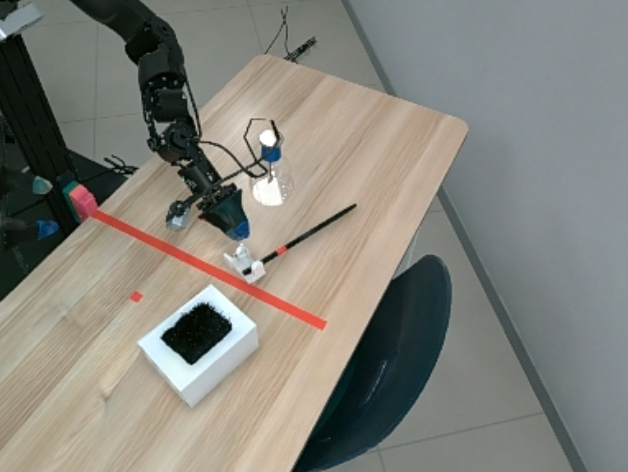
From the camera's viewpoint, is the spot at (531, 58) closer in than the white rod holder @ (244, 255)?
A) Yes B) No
B
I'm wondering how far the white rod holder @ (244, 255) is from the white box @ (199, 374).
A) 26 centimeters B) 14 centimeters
A
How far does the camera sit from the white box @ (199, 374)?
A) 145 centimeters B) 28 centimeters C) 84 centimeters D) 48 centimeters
C
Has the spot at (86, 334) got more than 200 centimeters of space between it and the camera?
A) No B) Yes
A
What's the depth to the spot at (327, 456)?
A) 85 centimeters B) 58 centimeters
A
